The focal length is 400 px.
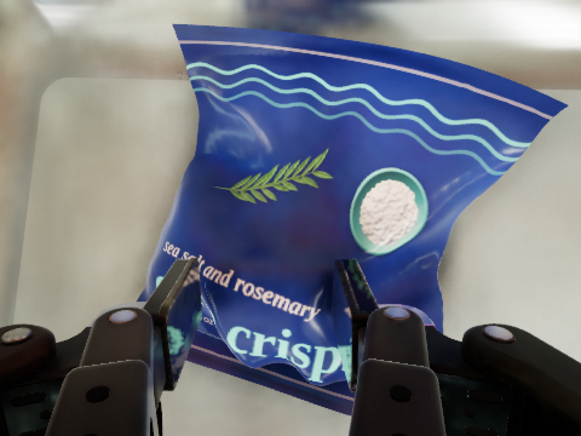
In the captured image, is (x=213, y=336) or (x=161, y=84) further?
(x=161, y=84)

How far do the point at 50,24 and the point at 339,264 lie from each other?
0.591 feet

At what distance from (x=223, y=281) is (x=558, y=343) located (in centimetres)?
13.7

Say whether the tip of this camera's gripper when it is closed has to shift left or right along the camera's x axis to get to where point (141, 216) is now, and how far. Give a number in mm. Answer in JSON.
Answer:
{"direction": "left", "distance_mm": 62}

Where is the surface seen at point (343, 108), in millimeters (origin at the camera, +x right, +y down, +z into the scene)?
(19, -40, 148)

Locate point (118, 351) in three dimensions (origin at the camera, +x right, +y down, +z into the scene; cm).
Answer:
(-3.1, 2.4, 7.1)

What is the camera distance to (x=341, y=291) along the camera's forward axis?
109mm

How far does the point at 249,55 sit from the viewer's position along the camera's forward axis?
5.81 inches

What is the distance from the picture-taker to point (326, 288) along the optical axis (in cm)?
13.0

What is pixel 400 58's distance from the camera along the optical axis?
13.8 cm

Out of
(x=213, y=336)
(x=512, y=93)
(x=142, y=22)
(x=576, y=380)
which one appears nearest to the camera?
(x=576, y=380)

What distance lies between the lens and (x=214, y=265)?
0.14 m

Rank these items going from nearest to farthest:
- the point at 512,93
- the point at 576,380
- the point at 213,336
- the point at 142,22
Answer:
the point at 576,380 < the point at 512,93 < the point at 213,336 < the point at 142,22

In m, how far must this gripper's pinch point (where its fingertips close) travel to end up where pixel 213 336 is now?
0.04

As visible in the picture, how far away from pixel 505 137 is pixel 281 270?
0.284 ft

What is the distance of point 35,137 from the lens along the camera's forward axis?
19.1 cm

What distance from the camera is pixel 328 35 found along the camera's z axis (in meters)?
0.18

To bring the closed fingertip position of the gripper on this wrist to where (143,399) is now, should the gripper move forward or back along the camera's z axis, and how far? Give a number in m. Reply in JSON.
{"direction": "back", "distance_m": 0.077}

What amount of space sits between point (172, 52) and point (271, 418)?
170 mm

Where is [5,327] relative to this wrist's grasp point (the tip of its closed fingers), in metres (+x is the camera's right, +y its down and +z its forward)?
(-0.050, 0.000, -0.052)

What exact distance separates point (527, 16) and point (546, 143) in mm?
53

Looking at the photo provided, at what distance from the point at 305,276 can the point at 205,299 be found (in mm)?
36

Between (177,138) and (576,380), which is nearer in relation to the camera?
(576,380)

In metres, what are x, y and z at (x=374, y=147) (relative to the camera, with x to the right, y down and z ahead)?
(0.030, -0.025, 0.142)

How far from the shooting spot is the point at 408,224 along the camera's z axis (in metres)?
0.14

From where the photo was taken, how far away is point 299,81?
0.489 ft

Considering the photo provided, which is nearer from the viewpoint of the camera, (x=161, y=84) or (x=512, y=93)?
(x=512, y=93)
